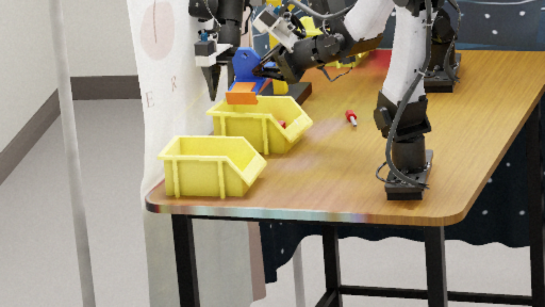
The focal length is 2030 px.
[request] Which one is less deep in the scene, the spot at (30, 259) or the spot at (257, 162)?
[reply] The spot at (257, 162)
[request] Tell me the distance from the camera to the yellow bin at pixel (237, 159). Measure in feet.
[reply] Around 12.4 feet
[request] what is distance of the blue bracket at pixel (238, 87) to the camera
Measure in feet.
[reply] Around 12.7 feet
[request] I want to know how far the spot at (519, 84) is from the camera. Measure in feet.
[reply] Around 13.8 feet
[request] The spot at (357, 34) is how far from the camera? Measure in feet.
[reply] Around 12.1 feet
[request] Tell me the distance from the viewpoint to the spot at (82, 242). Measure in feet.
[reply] Around 12.0 feet
